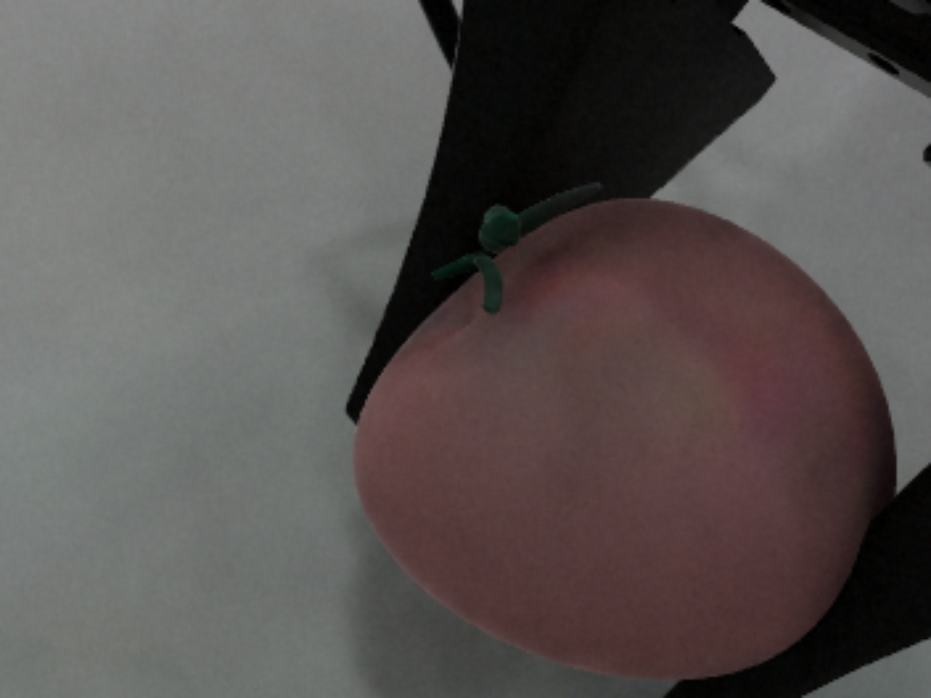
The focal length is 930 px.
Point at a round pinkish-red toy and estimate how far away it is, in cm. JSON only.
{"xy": [628, 416], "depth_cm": 8.4}
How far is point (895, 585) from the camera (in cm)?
8.9
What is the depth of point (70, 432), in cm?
18.7
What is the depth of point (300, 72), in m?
0.240
